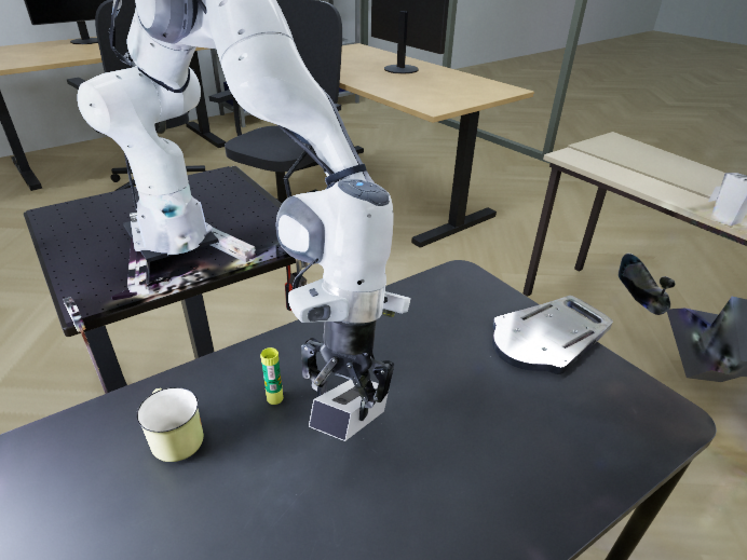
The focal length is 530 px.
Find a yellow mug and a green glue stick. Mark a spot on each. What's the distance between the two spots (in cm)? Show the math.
Yellow mug: pixel (176, 431), depth ≈ 82.4 cm
Green glue stick: pixel (270, 364), depth ≈ 91.3 cm
Gap in the image plane ≈ 16.1 cm
Depth gap = 91.3 - 82.4 = 8.9 cm
Distance = √(gap in the image plane² + depth gap²) = √(16.1² + 8.9²) = 18.4 cm
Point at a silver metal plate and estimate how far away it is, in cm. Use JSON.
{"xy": [571, 335], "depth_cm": 111.3}
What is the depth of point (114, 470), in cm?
85.6
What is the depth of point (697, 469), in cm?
174.0
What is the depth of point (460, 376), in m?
1.039
